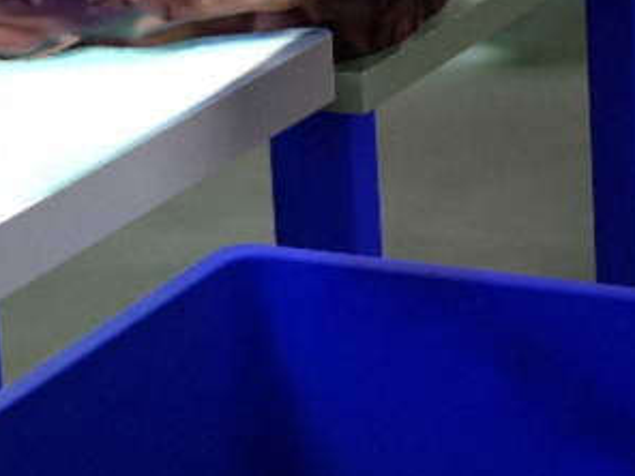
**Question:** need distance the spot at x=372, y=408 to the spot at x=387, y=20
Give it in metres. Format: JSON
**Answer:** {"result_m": 0.30}

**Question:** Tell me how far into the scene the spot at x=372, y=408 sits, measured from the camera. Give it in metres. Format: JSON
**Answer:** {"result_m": 2.49}

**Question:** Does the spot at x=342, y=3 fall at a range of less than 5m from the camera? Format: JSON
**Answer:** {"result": true}

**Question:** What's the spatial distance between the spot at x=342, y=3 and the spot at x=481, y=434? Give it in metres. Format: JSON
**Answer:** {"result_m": 0.33}

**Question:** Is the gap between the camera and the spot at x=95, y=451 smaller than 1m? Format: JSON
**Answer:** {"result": false}

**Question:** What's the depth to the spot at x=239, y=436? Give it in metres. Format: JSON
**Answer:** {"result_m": 2.51}

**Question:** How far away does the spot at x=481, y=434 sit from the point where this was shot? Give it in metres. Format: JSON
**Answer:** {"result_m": 2.46}

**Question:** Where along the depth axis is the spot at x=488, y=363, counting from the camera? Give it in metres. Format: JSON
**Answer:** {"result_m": 2.45}

